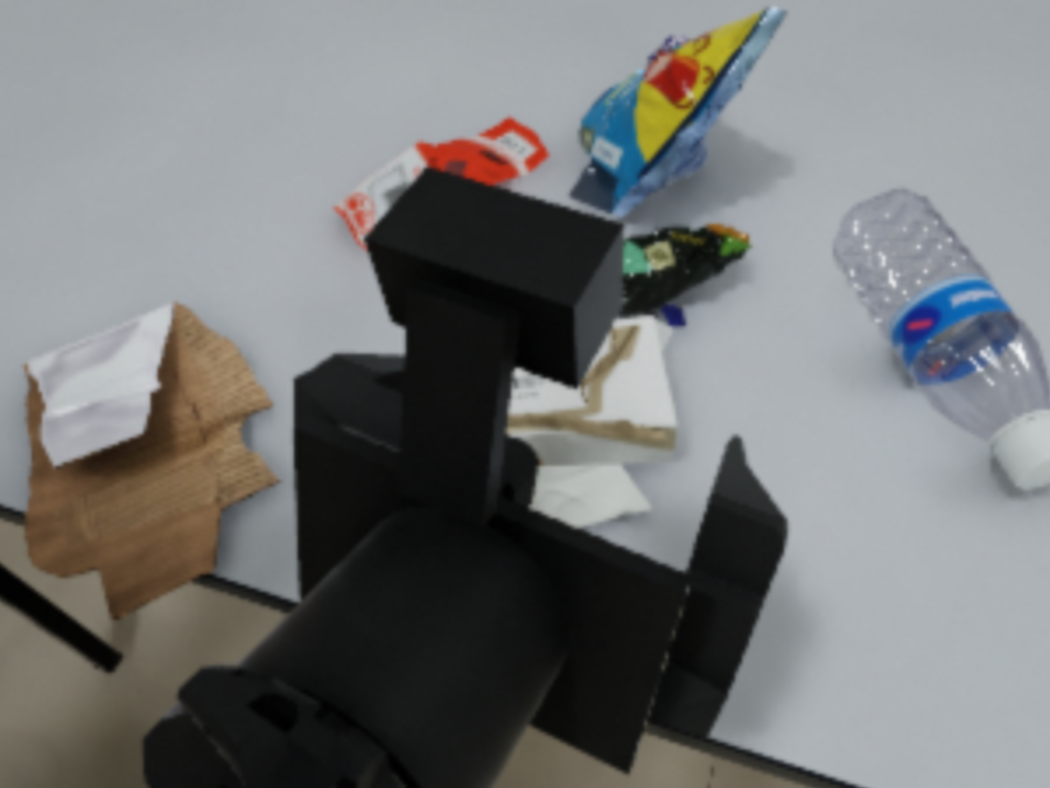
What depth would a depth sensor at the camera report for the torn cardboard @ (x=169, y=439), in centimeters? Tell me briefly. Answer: 37.7 centimetres, roughly.
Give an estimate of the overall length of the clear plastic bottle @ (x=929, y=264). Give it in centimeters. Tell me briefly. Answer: My estimate is 13.5 centimetres.
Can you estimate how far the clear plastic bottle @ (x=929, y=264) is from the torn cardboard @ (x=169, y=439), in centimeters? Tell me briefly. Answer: Straight line: 38.0 centimetres.
